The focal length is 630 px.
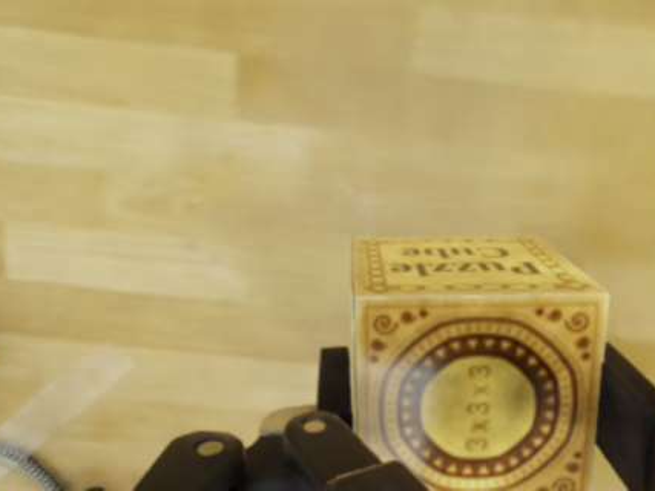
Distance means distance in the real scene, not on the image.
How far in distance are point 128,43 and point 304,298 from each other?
13.1cm

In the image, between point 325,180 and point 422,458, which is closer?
point 422,458

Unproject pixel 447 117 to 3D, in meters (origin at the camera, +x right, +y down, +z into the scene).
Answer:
(0.050, -0.054, 0.263)

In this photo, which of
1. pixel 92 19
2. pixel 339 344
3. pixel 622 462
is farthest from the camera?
pixel 339 344

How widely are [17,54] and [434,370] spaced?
8.72 inches

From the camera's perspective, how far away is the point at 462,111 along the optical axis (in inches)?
10.30

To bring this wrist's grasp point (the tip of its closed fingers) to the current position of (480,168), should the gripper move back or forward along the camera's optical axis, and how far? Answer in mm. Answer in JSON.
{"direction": "forward", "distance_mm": 101}

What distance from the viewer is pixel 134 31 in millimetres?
260

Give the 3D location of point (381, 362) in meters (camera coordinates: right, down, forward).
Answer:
(0.013, 0.027, 0.146)

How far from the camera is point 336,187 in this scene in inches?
10.70

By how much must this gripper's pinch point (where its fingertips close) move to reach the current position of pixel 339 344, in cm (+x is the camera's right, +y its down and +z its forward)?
(-3.0, 1.2, 12.3)

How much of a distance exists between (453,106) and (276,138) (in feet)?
0.248

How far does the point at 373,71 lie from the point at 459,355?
0.151 metres

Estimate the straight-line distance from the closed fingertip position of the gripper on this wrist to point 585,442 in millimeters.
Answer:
34

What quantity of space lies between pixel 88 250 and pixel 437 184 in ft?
0.516

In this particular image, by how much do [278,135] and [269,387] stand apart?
117 millimetres

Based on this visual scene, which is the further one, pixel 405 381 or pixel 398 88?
pixel 398 88

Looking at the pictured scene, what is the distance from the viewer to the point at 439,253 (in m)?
0.177

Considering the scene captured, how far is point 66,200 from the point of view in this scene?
278 mm

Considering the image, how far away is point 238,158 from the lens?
0.271m

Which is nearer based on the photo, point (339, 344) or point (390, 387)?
point (390, 387)

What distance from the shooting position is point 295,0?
0.835 ft

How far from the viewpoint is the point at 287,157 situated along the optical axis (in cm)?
26.9

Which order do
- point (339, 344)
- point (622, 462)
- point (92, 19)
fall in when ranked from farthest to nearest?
point (339, 344) → point (92, 19) → point (622, 462)

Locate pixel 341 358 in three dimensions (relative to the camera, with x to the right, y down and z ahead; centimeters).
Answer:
(0.3, 2.7, 15.2)

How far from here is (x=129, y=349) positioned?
293mm

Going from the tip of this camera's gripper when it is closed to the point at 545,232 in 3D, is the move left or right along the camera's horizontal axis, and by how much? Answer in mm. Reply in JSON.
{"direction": "right", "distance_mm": 60}
